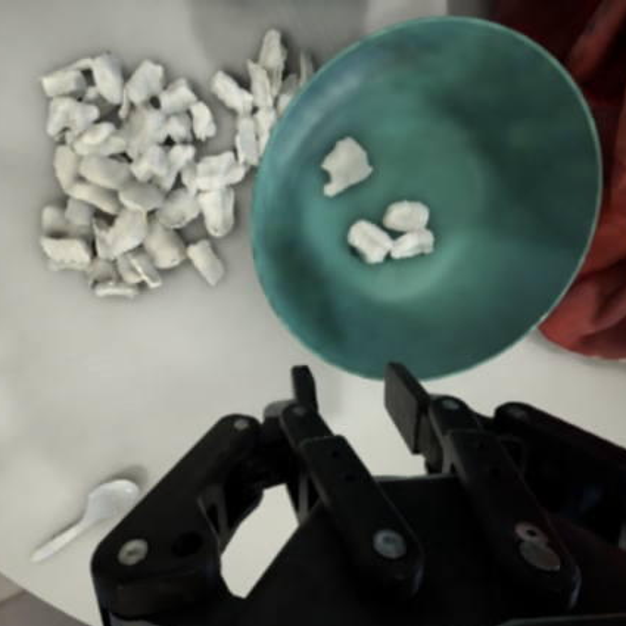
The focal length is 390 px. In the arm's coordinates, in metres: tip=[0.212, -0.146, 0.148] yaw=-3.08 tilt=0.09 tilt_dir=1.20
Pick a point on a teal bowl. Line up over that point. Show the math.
Teal bowl: pixel (523, 184)
Spot straight below the gripper: (324, 319)
Gap right in the image ≈ 0.113 m
Gap up in the image ≈ 0.079 m
Image right, in the arm's axes = (cos(yaw), sin(yaw)) = (cos(-3.08), sin(-3.08)) = (-0.998, -0.062)
Image up, in the arm's axes = (-sin(yaw), cos(yaw)) = (0.062, -0.998)
Move = gap right × image right + gap up × image up = 0.113 × (-0.998, -0.062) + 0.079 × (0.062, -0.998) = (-0.108, -0.086) m
New position = tip + move = (0.212, -0.146) + (-0.108, -0.086) = (0.104, -0.232) m
Length of the move = √((-0.108)² + (-0.086)²) = 0.138 m
Lined up before moving (within 0.02 m)? 0.138 ≥ 0.02, so no
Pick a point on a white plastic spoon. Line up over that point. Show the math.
White plastic spoon: pixel (114, 494)
Spot straight below the gripper: (324, 319)
Gap right in the image ≈ -0.167 m
Gap up in the image ≈ -0.164 m
Image right, in the arm's axes = (cos(yaw), sin(yaw)) = (cos(-3.08), sin(-3.08)) = (-0.998, -0.062)
Image up, in the arm's axes = (-sin(yaw), cos(yaw)) = (0.062, -0.998)
Move = gap right × image right + gap up × image up = -0.167 × (-0.998, -0.062) + (-0.164) × (0.062, -0.998) = (0.156, 0.174) m
New position = tip + move = (0.212, -0.146) + (0.156, 0.174) = (0.368, 0.028) m
Length of the move = √(0.156² + 0.174²) = 0.234 m
Lined up before moving (within 0.02 m)? 0.234 ≥ 0.02, so no
